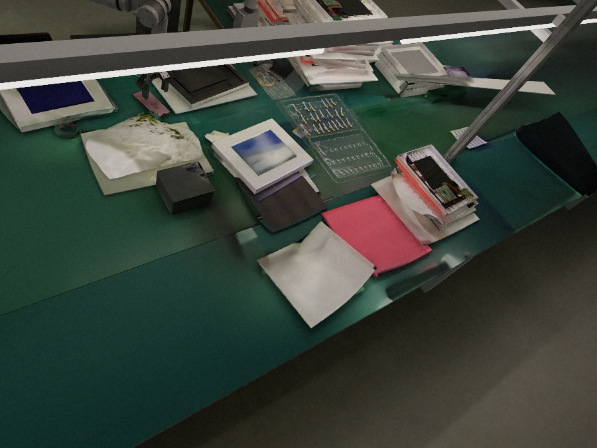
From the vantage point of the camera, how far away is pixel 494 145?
2222mm

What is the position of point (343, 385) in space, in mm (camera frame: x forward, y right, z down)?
(2012, 207, 749)

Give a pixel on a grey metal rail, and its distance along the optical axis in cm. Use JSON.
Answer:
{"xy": [570, 22], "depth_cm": 145.2}

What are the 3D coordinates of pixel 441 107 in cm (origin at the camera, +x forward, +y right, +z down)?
(226.6, 74.1, -60.2)

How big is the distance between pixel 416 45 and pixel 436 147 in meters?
0.680

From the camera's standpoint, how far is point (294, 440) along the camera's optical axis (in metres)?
1.814

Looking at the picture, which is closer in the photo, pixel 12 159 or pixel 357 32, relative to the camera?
pixel 357 32

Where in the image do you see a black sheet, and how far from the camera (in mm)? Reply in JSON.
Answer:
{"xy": [269, 209], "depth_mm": 1520}

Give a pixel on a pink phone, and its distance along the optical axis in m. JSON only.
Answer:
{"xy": [153, 107], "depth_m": 1.609}

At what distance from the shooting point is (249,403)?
1.834m

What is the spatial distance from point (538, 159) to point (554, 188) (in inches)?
7.05

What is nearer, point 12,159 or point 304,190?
point 12,159

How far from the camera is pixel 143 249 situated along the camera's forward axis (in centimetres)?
130.2

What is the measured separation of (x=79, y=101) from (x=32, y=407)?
983 millimetres

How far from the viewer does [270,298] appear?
4.410 ft

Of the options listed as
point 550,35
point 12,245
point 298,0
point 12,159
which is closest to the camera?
point 12,245

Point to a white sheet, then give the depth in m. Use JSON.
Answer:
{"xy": [322, 257], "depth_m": 1.455}

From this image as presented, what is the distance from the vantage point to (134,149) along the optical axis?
143.7 cm

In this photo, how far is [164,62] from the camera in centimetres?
76.6

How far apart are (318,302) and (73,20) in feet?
8.384

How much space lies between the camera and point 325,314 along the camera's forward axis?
1342 mm
